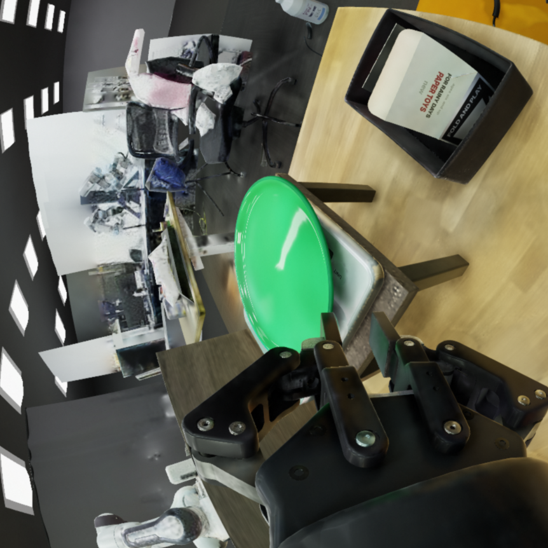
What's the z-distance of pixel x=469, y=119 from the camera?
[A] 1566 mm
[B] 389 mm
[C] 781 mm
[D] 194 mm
D
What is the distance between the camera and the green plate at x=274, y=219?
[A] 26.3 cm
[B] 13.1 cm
A
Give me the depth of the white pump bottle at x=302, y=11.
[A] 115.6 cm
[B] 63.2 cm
A
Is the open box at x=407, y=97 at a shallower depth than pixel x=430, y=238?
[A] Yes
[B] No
A
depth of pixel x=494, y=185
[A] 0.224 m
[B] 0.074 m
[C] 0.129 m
A
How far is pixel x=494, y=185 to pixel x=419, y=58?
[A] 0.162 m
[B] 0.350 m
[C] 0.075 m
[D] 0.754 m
A
